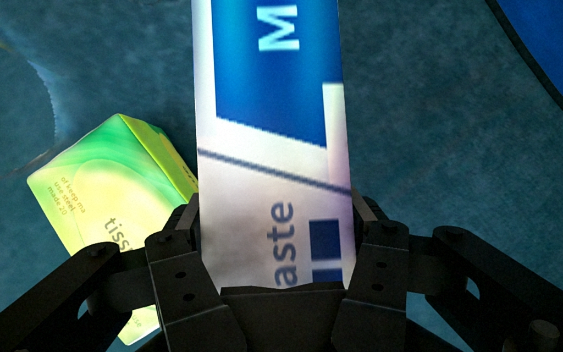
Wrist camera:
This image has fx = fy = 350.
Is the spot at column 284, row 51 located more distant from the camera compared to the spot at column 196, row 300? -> Yep.
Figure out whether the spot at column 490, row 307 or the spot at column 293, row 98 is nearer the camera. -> The spot at column 490, row 307.
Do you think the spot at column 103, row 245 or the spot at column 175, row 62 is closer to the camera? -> The spot at column 103, row 245.
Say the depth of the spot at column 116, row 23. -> 0.296 m.
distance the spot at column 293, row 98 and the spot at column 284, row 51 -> 0.017 m.
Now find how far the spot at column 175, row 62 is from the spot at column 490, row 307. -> 0.284 m.
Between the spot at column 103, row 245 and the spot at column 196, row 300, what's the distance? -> 0.046 m.
